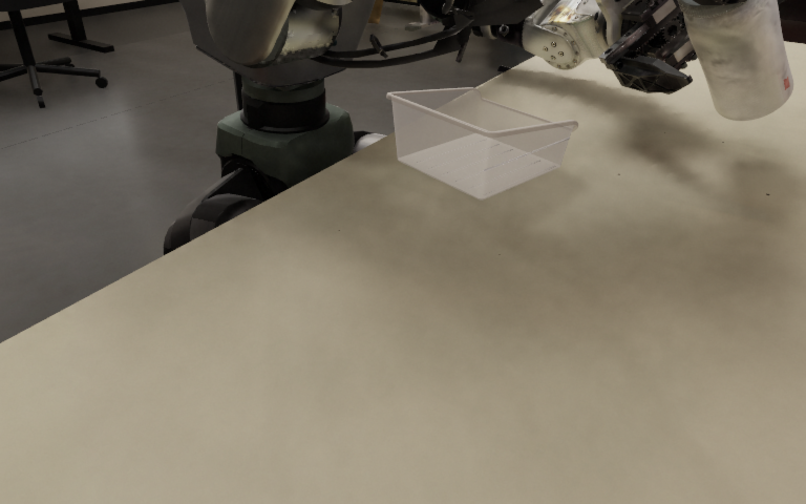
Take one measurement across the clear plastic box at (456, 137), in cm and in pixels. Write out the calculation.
True size ≈ 12.2 cm
Edges: (393, 117), (554, 169)
Size in pixels = sqrt((554 - 393)^2 + (169 - 117)^2) = 169 px
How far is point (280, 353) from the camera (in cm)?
25.7
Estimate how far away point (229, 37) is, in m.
0.36
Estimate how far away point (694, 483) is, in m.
0.21
